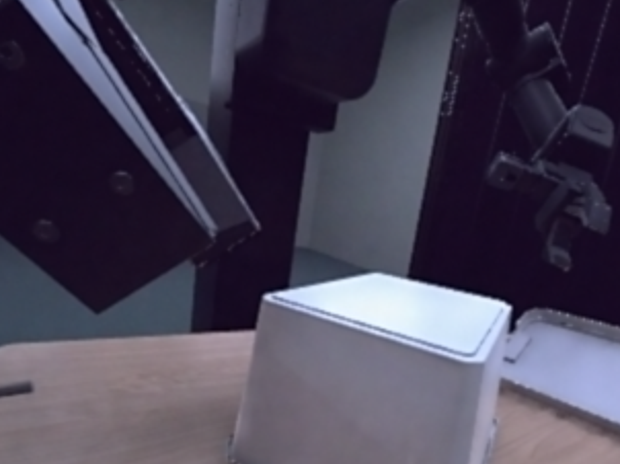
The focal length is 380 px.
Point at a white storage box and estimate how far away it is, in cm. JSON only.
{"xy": [391, 454], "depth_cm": 22.0}
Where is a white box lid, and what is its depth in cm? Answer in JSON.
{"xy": [575, 366], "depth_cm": 51.0}
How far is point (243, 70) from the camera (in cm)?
57.3
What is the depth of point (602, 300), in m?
1.594
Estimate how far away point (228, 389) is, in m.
0.388
